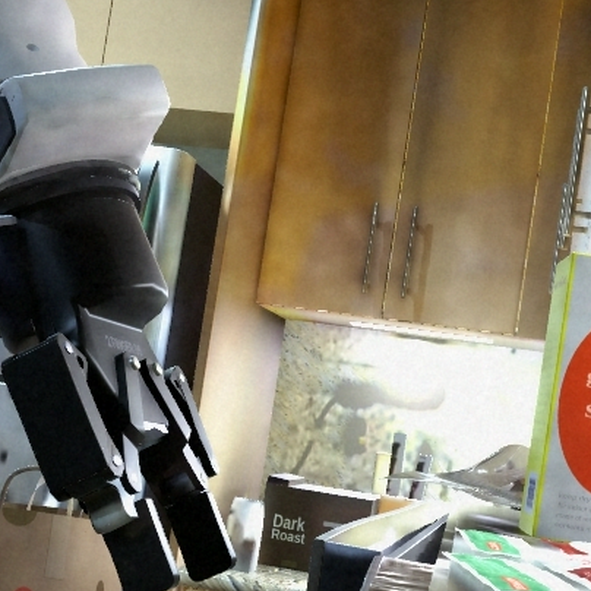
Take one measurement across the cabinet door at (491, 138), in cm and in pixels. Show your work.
Physical span ≈ 29.0 cm
Opposite edges: (411, 127), (541, 145)
Span in pixels = √((541 - 411)² + (145 - 127)²) = 131 px
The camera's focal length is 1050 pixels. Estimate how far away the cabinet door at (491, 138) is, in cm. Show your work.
Distance from the camera = focal length · physical span / span in pixels = 1050 · 29.0 / 131 = 232.4 cm
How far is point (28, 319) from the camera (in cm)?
42.9
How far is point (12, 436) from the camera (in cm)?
207.2
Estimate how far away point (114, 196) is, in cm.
45.2
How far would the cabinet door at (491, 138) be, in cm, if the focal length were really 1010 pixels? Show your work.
Distance from the camera = focal length · physical span / span in pixels = 1010 · 29.0 / 131 = 223.6 cm
